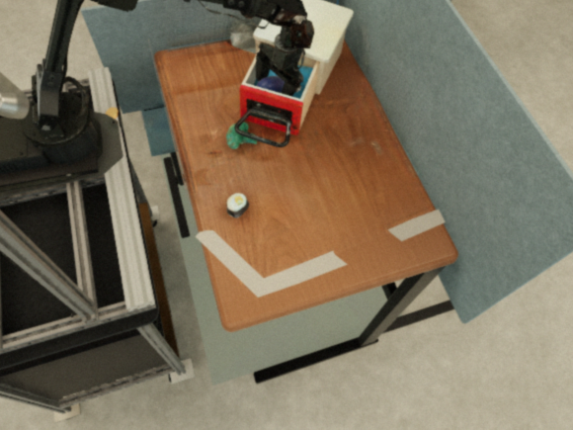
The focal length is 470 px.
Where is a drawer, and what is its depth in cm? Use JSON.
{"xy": [288, 119], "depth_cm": 82.8}
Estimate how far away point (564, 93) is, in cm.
190.3
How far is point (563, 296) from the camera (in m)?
1.457
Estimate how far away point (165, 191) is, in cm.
153.7
